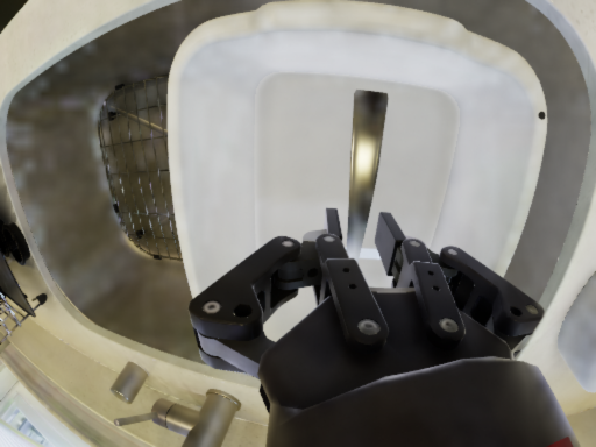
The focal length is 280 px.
[INFO] foreground pick, the steel tap lever near (165, 404) vs the steel spoon near (366, 174): The steel spoon
[INFO] depth of the dish rack near (9, 281): 29.9 cm
[INFO] the wire grid near (118, 210) distance from lens: 51.7 cm
[INFO] camera depth of the steel air gap cap near (129, 374): 34.6 cm
